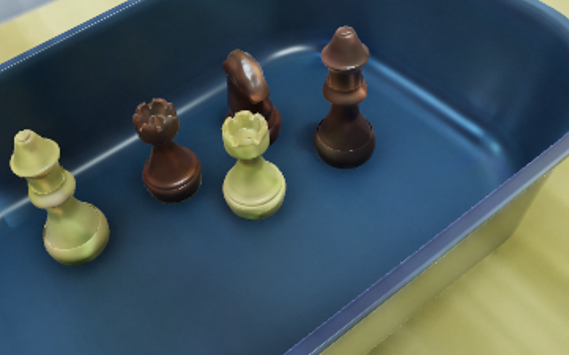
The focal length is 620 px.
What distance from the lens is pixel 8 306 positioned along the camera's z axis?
0.229 metres

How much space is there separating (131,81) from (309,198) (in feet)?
0.309

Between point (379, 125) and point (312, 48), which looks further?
point (312, 48)

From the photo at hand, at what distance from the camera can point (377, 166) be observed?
26.1 centimetres

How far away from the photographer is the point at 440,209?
246 millimetres

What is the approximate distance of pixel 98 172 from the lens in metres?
0.268

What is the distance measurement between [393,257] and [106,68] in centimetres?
14.0

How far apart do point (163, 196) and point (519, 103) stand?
14.4 centimetres

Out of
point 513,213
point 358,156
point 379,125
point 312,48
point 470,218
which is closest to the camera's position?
point 470,218

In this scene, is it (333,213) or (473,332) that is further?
(333,213)

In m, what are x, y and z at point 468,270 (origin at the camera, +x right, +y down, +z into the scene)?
(0.064, 0.032, 0.226)

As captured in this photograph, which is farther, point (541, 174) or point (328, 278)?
point (328, 278)

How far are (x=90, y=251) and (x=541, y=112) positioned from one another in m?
0.176

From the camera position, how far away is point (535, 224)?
243 millimetres

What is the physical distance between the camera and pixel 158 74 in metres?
0.275

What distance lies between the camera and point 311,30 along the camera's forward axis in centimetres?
30.8

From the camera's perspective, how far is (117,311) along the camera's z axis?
8.87 inches

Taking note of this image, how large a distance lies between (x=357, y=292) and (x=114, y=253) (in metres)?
0.094

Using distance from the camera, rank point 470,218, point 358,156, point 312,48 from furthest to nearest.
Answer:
1. point 312,48
2. point 358,156
3. point 470,218

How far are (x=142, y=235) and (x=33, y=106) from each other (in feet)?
0.229

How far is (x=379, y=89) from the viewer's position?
11.41 inches

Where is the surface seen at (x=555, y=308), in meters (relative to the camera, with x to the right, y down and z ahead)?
(0.090, 0.043, 0.222)

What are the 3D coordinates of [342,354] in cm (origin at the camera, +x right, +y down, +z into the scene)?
(1.7, 5.1, 18.7)
